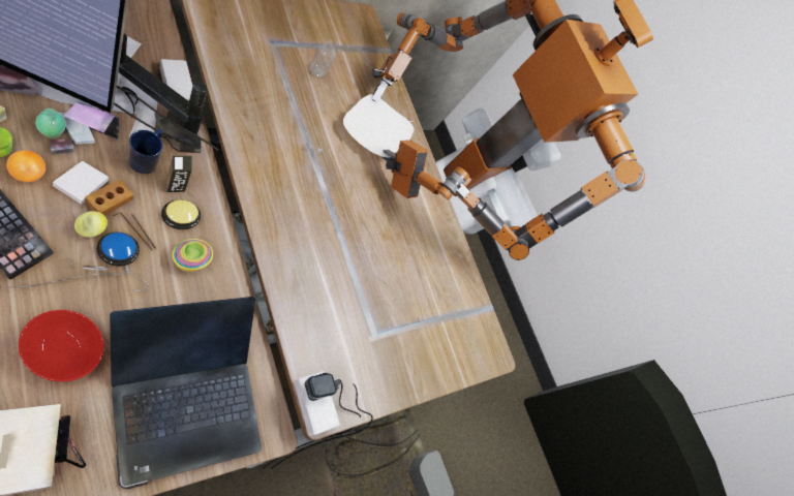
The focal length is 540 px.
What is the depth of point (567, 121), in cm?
167.6
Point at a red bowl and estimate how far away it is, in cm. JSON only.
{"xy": [66, 354], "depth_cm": 120.9}
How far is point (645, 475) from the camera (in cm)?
225.3
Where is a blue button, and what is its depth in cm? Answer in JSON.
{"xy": [112, 246], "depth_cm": 131.9}
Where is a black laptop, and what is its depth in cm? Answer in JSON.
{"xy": [164, 360], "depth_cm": 125.3}
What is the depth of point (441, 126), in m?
3.237
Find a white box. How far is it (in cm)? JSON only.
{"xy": [83, 186], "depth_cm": 135.7}
